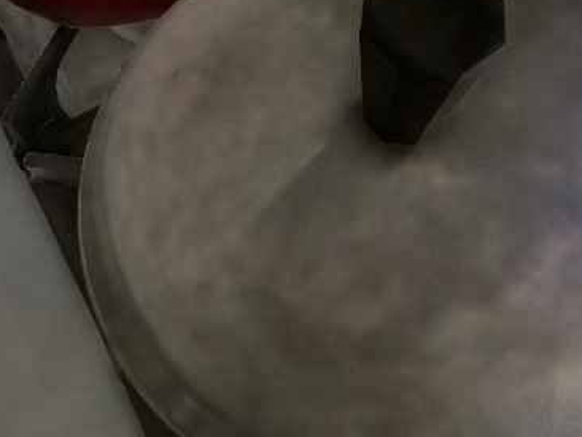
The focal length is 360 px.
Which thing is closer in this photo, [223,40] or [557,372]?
[557,372]

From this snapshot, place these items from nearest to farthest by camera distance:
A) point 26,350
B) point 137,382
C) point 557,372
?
point 557,372 < point 137,382 < point 26,350

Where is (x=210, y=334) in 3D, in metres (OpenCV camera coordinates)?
(-0.015, 0.023, 0.075)

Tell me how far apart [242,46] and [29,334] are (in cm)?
17.2

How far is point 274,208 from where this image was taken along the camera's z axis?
0.07 metres

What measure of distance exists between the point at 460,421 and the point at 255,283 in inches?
1.81

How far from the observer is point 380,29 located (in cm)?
5.0

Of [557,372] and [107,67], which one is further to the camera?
[107,67]

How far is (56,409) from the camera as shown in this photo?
0.17m

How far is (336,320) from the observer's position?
2.69 inches

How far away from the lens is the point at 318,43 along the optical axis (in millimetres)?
83

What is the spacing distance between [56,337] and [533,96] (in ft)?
0.68

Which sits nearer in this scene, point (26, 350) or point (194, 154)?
point (194, 154)

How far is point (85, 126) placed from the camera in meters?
0.20

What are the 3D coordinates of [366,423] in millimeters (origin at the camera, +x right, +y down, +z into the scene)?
(15, 38, 68)

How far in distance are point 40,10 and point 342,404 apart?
0.21m

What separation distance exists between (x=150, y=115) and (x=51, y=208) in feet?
0.44

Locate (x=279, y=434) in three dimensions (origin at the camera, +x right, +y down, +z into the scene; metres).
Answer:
(-0.002, 0.041, 0.072)

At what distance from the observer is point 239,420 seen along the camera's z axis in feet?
0.24

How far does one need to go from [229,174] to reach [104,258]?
3.7 centimetres

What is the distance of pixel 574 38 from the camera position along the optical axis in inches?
3.08

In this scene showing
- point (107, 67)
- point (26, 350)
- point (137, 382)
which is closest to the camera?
point (137, 382)

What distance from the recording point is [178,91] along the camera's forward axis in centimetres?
8.9
